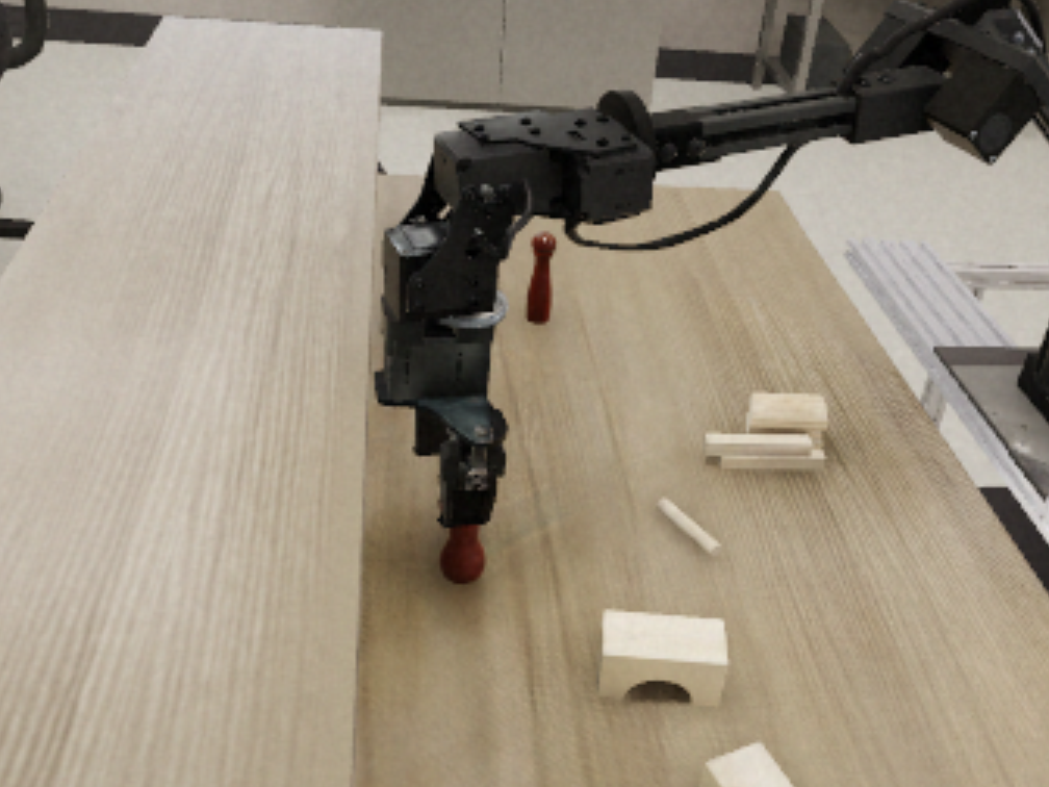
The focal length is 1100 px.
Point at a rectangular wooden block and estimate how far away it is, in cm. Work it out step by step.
Pixel: (682, 651)
Edges: (596, 653), (727, 664)
Apparent size = sqrt((727 - 596)^2 + (664 - 653)^2) = 131 px
Real size: about 6.2 cm
Depth = focal length * real size / apparent size = 1100 * 6.2 / 131 = 52.1 cm
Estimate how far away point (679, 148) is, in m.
0.51
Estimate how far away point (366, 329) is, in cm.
54.5
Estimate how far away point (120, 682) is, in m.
0.35
